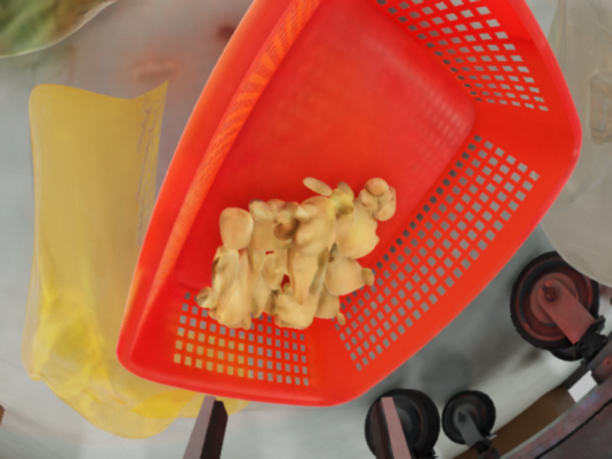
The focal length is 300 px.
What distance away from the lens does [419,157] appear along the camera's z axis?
0.790ft

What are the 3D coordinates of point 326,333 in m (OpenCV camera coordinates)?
(0.023, 0.116, 0.317)

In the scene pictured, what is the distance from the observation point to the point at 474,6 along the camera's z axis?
110 mm

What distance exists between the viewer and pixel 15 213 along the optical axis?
0.19 m

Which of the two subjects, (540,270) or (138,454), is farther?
(138,454)

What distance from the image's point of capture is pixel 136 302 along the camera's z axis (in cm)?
14.2

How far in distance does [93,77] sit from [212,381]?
257 mm

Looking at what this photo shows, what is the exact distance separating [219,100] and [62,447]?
112.8 centimetres

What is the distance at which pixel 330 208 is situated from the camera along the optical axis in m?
0.20

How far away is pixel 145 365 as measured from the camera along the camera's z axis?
7.57 inches

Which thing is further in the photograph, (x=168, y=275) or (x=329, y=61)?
(x=168, y=275)

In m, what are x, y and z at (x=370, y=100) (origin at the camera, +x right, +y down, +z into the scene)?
(0.048, -0.096, 0.204)

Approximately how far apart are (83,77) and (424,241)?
31.3 centimetres

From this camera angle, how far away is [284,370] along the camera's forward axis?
268 millimetres

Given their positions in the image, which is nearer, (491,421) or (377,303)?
(377,303)

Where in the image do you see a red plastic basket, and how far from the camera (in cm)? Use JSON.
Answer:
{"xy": [313, 111], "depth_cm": 20.0}

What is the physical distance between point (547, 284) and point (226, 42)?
474 millimetres

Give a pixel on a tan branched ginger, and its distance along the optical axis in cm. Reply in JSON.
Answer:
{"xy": [308, 216], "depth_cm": 20.3}

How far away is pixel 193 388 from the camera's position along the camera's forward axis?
20.8 centimetres
